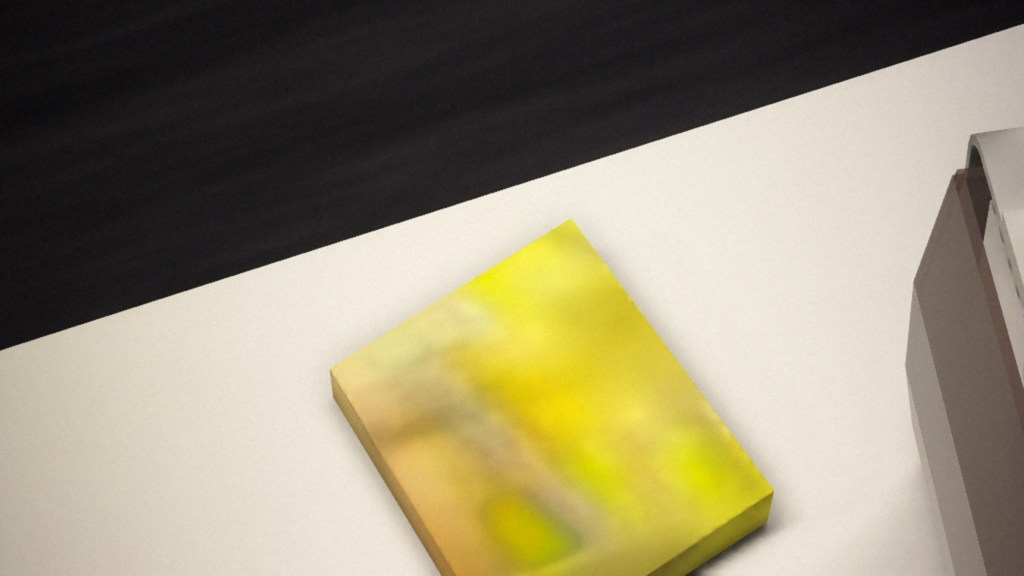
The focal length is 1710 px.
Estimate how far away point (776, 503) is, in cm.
41.7
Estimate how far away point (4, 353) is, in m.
0.466
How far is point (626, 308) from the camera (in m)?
0.431
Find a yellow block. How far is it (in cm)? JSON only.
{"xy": [471, 429], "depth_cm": 42.2}
